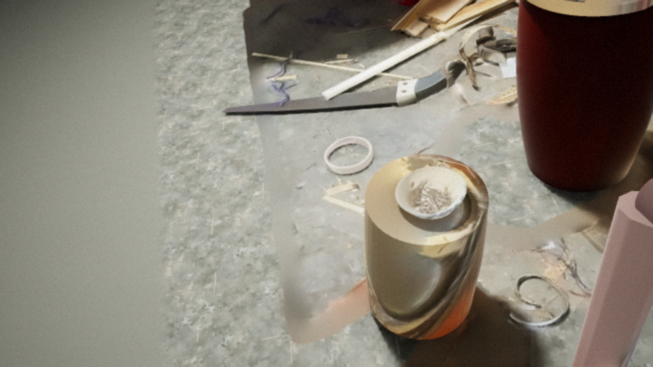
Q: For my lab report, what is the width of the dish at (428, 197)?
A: About 8 cm across.
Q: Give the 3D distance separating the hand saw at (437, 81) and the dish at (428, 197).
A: Approximately 55 cm.
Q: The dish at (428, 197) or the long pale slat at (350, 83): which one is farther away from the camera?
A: the long pale slat
